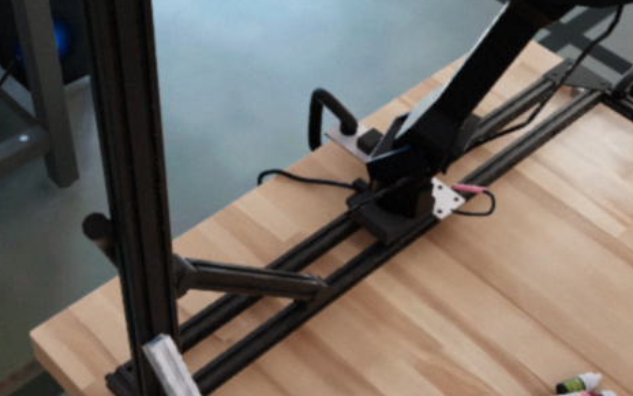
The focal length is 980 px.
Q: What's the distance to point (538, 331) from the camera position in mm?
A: 1041 mm
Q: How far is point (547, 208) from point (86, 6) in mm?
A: 721 mm
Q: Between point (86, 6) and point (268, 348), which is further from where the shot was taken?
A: point (268, 348)
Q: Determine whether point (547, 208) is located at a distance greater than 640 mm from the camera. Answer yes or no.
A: yes
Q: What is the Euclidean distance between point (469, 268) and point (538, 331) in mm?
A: 106 mm
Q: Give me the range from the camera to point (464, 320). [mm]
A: 1046 mm
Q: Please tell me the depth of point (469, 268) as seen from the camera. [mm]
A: 1096 mm
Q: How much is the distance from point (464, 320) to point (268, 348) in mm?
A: 214 mm
